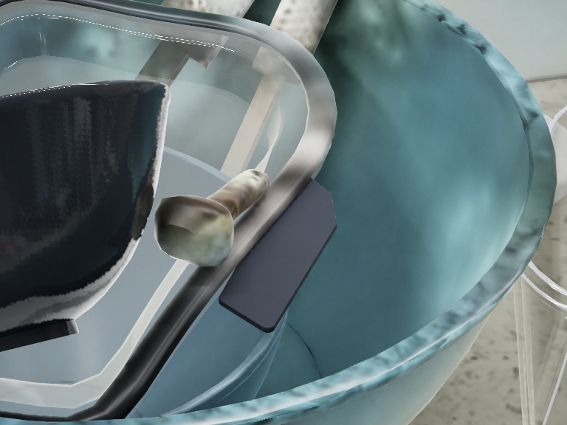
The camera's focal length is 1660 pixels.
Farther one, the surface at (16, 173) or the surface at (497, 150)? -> the surface at (497, 150)
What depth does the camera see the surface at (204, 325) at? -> 52.1 cm
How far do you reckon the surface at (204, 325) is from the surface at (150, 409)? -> 3.2 cm
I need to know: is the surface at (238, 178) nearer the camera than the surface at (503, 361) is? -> yes
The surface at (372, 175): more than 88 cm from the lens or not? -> no
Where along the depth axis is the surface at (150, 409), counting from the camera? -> 52.5 cm
